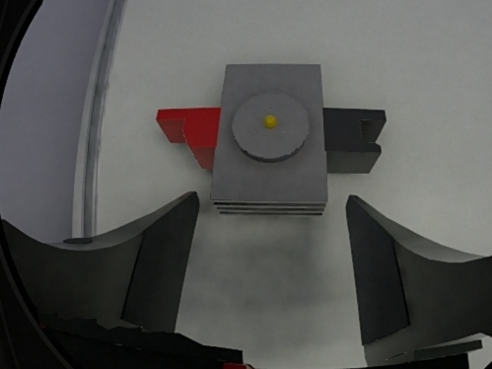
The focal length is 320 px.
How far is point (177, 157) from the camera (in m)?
0.188
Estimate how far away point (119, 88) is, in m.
0.197
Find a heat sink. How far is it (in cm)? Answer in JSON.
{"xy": [286, 143], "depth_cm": 14.5}
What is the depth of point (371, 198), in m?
0.182
